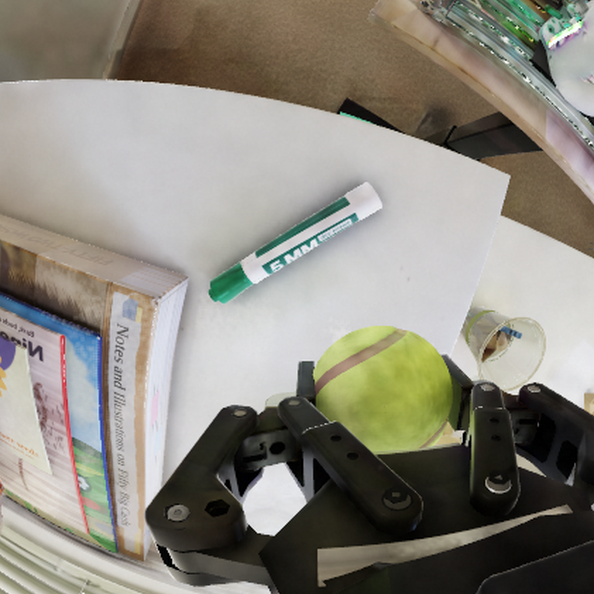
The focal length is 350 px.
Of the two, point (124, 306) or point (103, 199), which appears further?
point (103, 199)

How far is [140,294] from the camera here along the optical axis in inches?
7.11

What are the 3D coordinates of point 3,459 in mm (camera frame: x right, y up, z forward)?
(-279, -154, 225)

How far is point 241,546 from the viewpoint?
67mm

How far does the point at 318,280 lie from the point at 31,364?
207 millimetres

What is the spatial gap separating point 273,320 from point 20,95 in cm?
28.7

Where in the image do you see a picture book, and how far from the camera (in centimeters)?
(91, 433), 20.5 centimeters

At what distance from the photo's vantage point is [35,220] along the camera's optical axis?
0.223m

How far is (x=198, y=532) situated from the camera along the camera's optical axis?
6.3cm

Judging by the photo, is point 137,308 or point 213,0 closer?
point 137,308

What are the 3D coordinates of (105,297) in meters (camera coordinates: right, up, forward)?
(-0.111, 0.000, 0.182)

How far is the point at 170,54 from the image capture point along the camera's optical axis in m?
1.096

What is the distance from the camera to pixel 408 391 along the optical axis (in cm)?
11.6

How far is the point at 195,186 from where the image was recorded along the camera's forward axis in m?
0.214

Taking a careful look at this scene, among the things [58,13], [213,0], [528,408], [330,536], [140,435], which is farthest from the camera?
[213,0]

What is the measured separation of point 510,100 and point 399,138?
35.7 cm

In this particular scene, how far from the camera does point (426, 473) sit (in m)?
0.080

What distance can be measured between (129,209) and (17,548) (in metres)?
0.402
